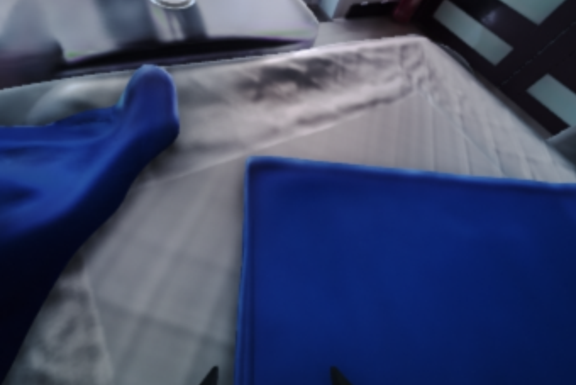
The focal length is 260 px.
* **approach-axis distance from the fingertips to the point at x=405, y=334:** 3.4 centimeters.
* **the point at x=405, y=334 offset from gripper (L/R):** Right 8.0 centimeters.
